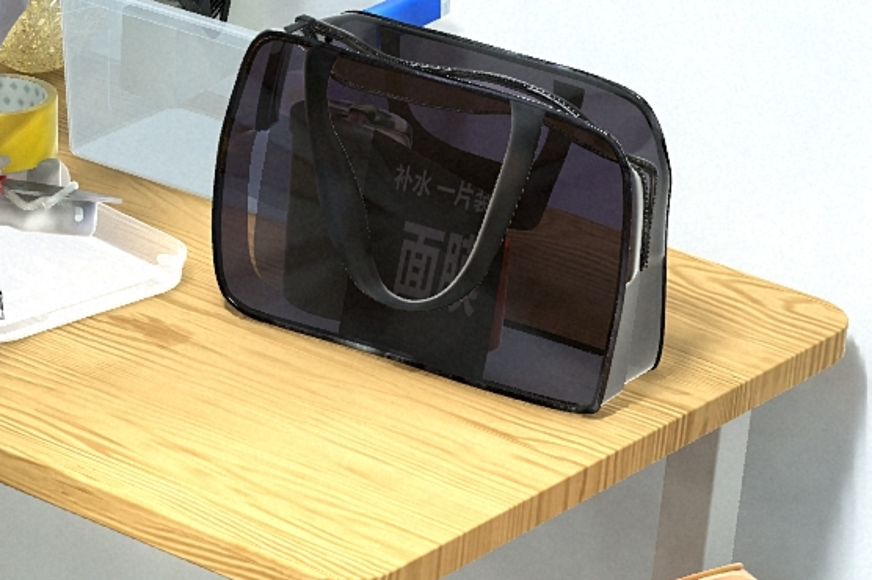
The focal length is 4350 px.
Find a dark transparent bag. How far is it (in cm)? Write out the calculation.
Pixel: (359, 206)
Endpoints: (218, 143), (666, 267)
Size in the image = √((666 − 218)² + (267 − 143)²) = 465 px
Actual size ≈ 30.8 cm
Distance from the camera = focal length × actual size / size in the image = 4350 × 30.8 / 465 = 288.1 cm
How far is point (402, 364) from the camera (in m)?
2.84
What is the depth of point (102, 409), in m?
2.75
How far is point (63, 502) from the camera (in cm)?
267.0
